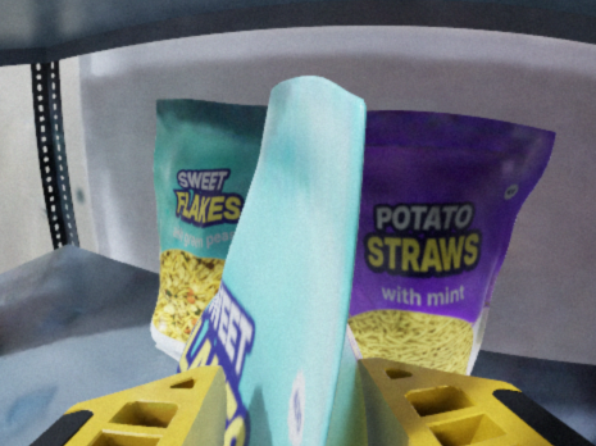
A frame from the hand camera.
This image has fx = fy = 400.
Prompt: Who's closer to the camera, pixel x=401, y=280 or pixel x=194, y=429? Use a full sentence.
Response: Comparing pixel x=401, y=280 and pixel x=194, y=429, the smaller distance from the camera belongs to pixel x=194, y=429.

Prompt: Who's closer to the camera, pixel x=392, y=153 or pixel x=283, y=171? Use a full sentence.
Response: Comparing pixel x=392, y=153 and pixel x=283, y=171, the smaller distance from the camera belongs to pixel x=283, y=171.

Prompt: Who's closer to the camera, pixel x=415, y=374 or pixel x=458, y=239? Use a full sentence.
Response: Comparing pixel x=415, y=374 and pixel x=458, y=239, the smaller distance from the camera belongs to pixel x=415, y=374.

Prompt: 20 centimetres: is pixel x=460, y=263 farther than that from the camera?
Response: yes

